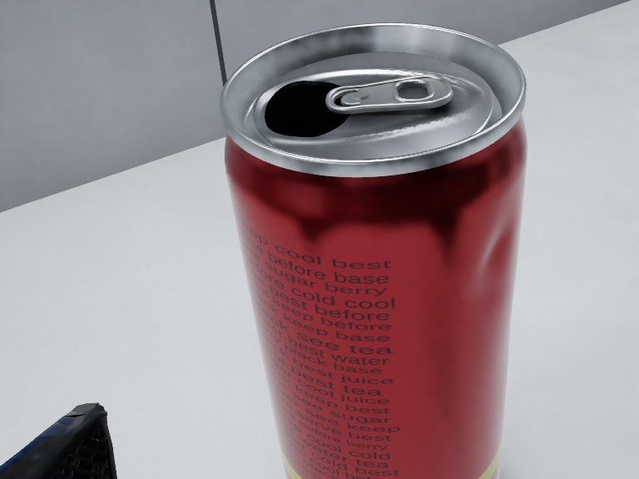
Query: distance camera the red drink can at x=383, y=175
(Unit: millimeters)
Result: ~116 mm
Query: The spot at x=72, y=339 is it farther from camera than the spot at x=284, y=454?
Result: Yep
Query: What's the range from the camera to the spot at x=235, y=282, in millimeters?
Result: ~322 mm
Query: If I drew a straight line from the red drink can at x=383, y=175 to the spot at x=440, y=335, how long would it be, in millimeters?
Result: ~37 mm
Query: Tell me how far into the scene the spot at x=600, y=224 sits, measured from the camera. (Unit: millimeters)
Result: ~332 mm
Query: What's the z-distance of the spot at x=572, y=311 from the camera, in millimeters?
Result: ~291 mm
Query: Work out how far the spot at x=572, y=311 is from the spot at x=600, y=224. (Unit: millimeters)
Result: ~60 mm
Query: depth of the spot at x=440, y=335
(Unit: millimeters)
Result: ~137 mm
